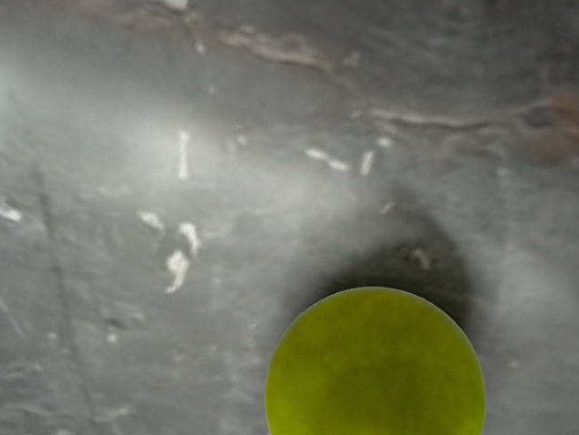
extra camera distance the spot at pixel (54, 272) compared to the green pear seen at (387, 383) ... 2.8 centimeters
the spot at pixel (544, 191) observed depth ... 13.2 centimeters
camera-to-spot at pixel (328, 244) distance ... 13.9 centimeters
